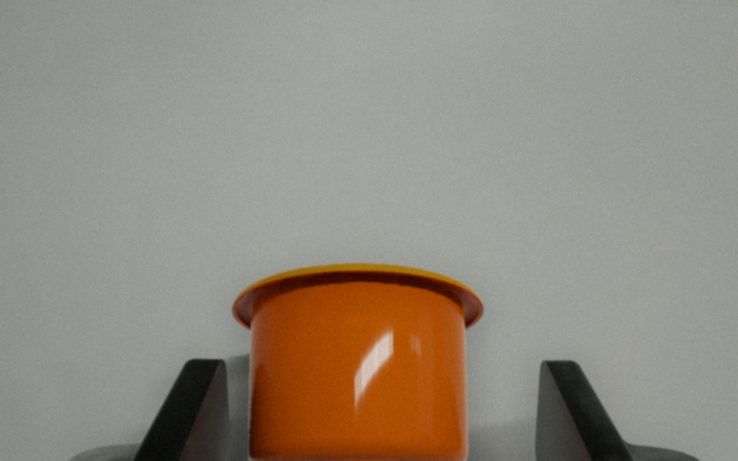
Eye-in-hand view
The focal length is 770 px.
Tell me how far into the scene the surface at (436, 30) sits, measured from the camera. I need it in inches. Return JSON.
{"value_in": 9.5}
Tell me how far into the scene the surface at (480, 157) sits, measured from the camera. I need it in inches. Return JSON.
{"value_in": 8.3}
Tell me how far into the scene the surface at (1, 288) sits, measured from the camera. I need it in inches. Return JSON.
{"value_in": 7.4}
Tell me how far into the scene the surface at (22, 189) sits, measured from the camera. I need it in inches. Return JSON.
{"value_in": 8.1}
